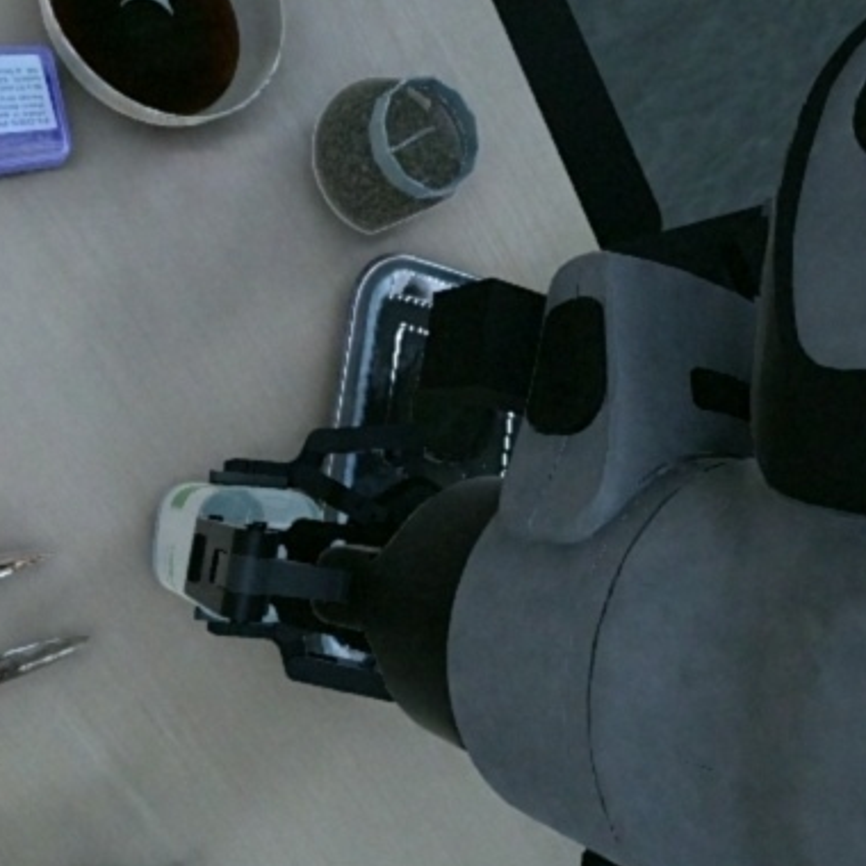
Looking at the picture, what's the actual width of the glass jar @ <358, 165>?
approx. 91 mm
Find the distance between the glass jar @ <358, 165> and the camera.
approx. 489 mm
